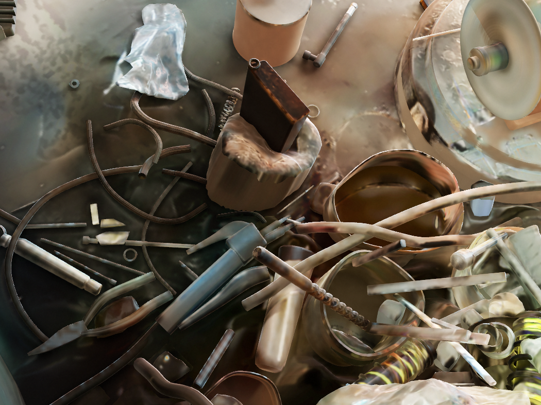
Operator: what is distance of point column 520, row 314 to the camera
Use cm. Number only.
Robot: 91.1
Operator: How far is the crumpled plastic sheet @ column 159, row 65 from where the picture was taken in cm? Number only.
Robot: 117.3
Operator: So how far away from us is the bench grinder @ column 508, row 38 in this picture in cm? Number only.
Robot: 93.9
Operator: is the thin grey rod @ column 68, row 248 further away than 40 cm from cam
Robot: yep
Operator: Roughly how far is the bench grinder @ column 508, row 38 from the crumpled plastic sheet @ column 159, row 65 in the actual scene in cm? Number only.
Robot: 56.7
